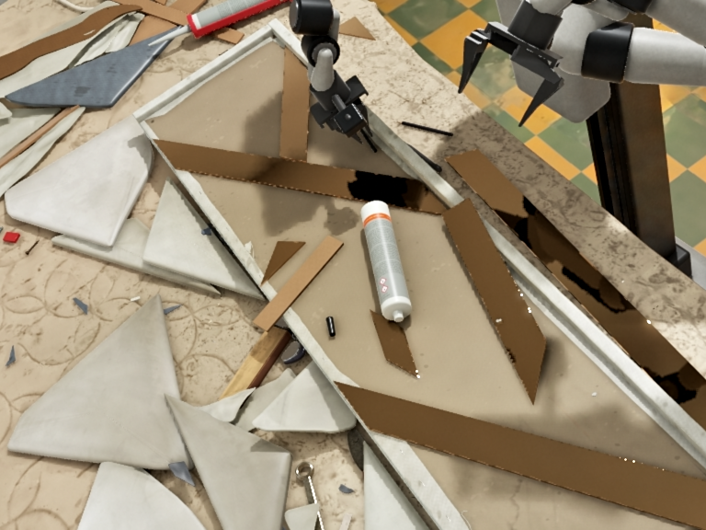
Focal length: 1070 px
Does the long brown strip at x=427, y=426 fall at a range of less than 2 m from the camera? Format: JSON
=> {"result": true}
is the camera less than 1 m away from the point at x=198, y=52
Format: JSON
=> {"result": false}
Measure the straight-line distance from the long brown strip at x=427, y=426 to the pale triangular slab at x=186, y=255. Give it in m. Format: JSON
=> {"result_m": 0.63}
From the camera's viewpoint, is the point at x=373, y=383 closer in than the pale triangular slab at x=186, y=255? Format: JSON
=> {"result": true}
